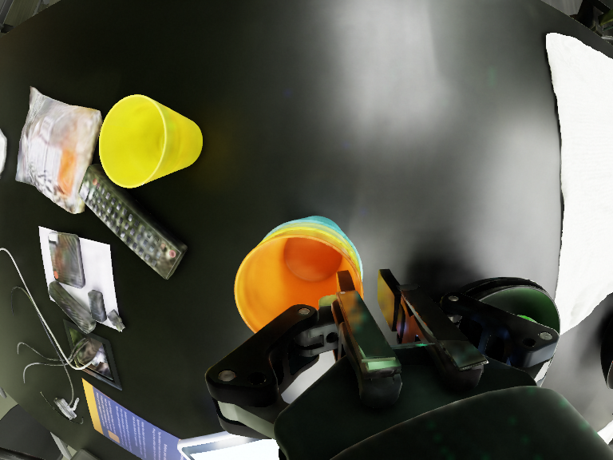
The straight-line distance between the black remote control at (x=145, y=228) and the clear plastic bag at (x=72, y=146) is 15.6 cm.
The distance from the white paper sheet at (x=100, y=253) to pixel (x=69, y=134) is 16.4 cm.
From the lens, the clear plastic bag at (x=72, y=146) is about 26.9 cm away.
